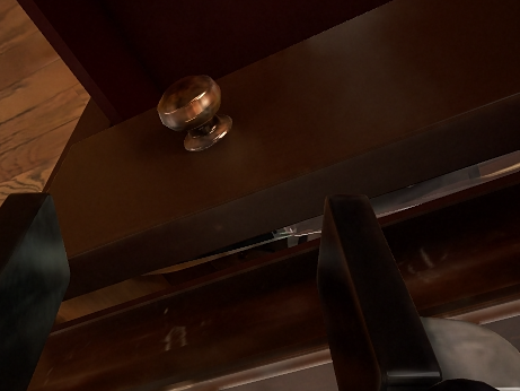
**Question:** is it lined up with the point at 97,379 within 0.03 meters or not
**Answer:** No.

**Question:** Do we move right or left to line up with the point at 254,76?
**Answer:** right

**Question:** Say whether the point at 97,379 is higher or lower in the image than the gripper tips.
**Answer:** Lower.

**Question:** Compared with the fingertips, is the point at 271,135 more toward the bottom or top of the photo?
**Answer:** Top.

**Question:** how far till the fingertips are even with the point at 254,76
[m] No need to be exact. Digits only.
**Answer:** 0.15

